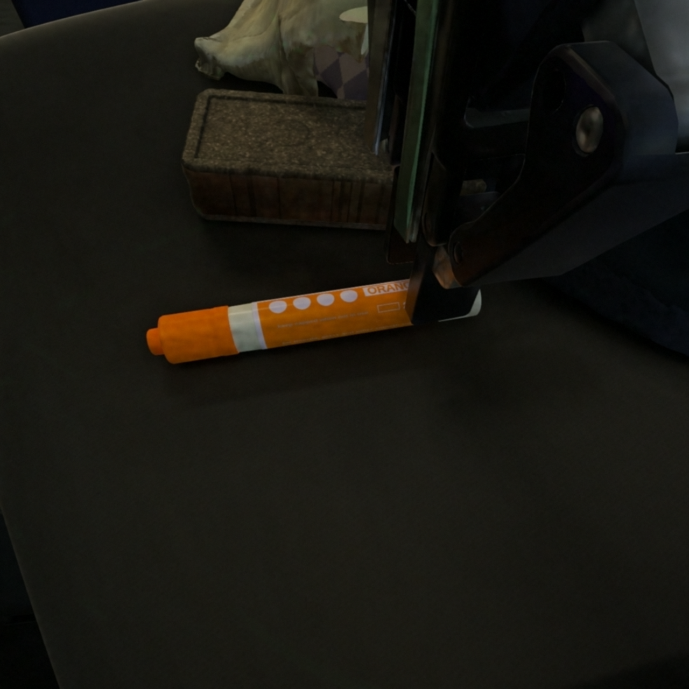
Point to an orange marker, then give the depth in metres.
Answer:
(334,312), 0.174 metres

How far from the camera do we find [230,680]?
13.1 centimetres

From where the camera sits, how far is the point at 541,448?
0.17 meters

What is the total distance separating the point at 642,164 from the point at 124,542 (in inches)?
6.48

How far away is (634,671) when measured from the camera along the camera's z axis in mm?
130

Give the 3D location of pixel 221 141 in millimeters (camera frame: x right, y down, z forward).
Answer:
(-50, -82, 195)

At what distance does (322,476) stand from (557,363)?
10.1 centimetres

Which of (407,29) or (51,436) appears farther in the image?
(51,436)

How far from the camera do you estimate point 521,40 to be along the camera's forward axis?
0.272 ft

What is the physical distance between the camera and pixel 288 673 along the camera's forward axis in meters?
0.13

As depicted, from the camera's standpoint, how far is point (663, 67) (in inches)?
2.51

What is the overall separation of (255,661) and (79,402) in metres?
0.11

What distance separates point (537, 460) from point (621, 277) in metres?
0.08

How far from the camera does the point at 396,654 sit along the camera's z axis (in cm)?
13.4

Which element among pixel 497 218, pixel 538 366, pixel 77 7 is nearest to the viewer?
pixel 497 218

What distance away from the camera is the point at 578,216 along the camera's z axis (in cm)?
7.4

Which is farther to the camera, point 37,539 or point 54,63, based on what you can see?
point 54,63

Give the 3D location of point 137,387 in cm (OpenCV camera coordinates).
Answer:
(-7.5, 1.6, 17.5)
